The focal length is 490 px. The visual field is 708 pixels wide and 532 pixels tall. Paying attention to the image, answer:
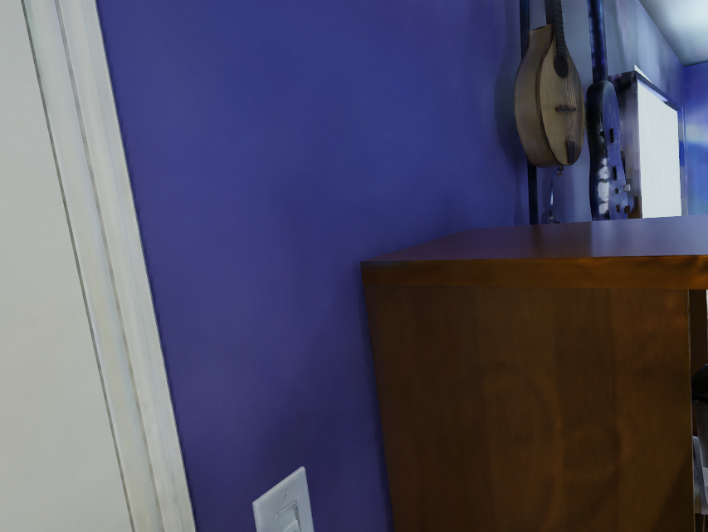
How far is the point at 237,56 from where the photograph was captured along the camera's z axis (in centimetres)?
55.0

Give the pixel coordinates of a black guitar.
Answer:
(603, 122)

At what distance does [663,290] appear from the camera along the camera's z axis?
457 mm

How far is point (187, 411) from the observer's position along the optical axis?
1.631 feet

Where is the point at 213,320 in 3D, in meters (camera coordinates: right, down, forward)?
(-0.146, 0.057, 0.522)

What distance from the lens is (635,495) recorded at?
508 mm

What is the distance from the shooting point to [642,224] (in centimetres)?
70.1

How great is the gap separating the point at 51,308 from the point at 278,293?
0.792 feet

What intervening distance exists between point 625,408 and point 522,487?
0.17m

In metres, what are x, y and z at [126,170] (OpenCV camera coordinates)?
(-0.195, -0.082, 0.433)

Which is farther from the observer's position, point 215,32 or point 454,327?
point 454,327

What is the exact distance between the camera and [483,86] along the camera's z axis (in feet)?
3.51

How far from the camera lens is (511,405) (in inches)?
22.80

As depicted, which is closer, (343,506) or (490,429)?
(490,429)

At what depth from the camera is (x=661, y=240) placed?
53.6 cm

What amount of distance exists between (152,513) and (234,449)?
0.10m

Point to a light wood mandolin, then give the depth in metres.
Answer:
[558, 99], 1.078 metres

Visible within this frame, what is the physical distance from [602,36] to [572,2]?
1.814ft
